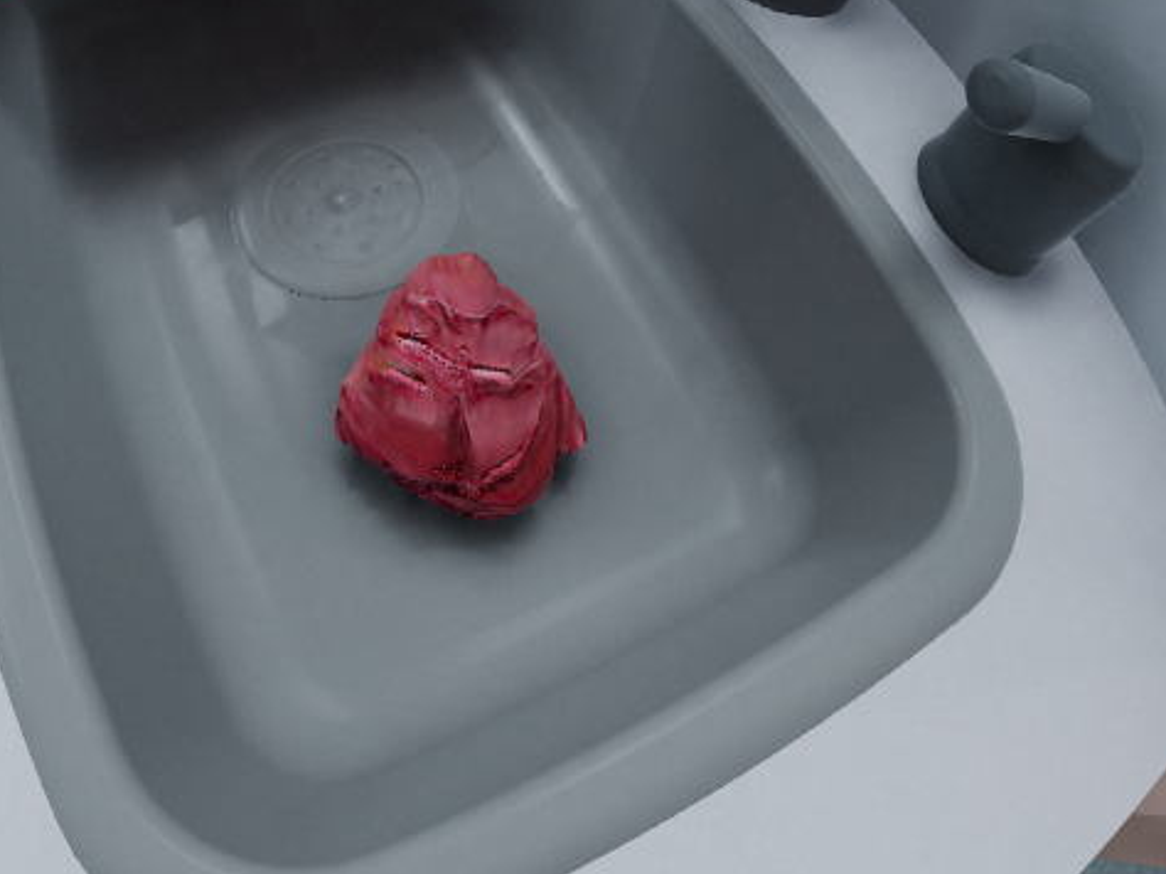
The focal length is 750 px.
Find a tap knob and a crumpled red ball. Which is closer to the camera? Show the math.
Tap knob: at (1078, 139), depth ≈ 9.8 cm
Crumpled red ball: at (461, 417), depth ≈ 14.2 cm
Comparison: 9.8 < 14.2
Closer to the camera: tap knob
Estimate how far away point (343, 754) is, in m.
0.148
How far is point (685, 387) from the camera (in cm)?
18.5
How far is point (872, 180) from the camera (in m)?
0.135
